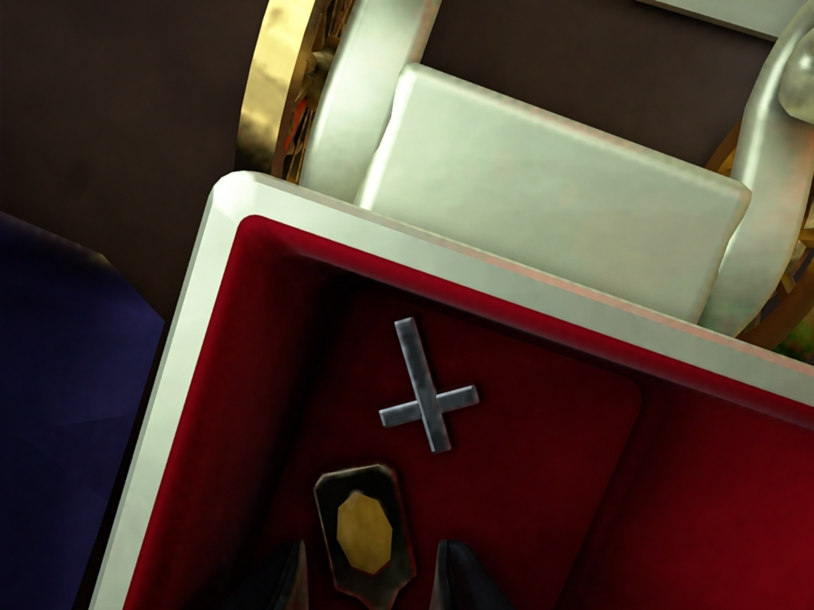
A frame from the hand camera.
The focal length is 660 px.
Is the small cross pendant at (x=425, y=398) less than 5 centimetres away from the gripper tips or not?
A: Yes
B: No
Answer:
A
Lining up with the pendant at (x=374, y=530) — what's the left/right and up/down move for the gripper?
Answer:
0.1 centimetres right, 0.5 centimetres up
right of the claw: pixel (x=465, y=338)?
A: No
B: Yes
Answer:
B
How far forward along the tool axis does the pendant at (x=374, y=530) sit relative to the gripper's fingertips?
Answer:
0.5 centimetres
